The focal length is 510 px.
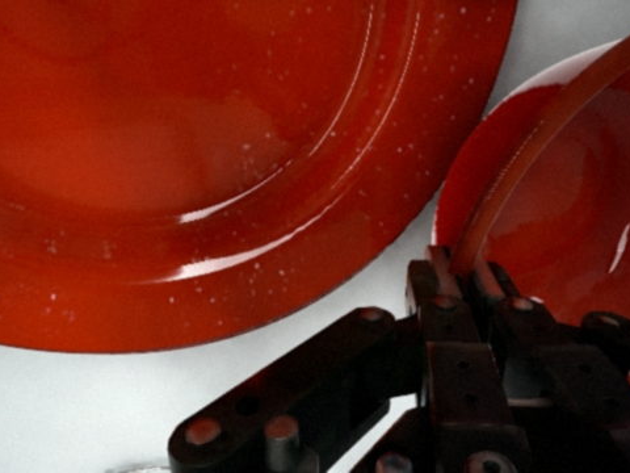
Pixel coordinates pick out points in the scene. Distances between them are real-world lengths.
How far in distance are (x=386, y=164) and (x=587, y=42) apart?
0.116 m

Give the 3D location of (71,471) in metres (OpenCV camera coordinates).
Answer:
(-0.131, 0.126, 0.279)

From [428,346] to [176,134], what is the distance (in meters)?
0.129

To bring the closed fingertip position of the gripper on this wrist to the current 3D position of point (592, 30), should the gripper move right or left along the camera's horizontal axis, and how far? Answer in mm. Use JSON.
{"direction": "right", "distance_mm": 81}

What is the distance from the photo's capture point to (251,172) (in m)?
0.207

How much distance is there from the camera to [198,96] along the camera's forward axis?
183mm

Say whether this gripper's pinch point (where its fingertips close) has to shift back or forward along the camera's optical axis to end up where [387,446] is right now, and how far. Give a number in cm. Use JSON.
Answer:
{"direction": "back", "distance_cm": 8.3}

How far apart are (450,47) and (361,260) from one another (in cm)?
8.8

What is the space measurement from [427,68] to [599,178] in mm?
99

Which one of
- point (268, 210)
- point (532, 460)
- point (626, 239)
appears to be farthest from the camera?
point (626, 239)

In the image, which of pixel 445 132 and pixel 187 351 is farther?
pixel 187 351

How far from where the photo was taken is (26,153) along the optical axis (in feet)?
0.592

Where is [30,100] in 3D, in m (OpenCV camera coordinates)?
(-0.093, -0.045, 0.171)

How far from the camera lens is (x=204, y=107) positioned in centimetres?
18.6

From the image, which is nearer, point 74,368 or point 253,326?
point 253,326

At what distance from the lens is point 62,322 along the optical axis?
0.636 ft

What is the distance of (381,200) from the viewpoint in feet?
0.670

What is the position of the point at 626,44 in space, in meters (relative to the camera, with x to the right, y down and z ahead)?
(0.077, -0.047, 0.123)

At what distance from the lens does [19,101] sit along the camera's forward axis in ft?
0.559

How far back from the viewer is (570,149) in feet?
0.683

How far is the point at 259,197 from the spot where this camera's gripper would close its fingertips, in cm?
8.4

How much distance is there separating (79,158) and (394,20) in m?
0.123

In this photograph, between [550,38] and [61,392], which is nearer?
[550,38]

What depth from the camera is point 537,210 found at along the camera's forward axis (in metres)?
0.218

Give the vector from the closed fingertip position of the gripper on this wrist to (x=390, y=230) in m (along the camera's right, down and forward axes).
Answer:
(-0.012, -0.014, 0.042)

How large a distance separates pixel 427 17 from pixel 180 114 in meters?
0.093

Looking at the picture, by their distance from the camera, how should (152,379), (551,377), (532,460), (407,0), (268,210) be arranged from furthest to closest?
(152,379)
(268,210)
(407,0)
(551,377)
(532,460)
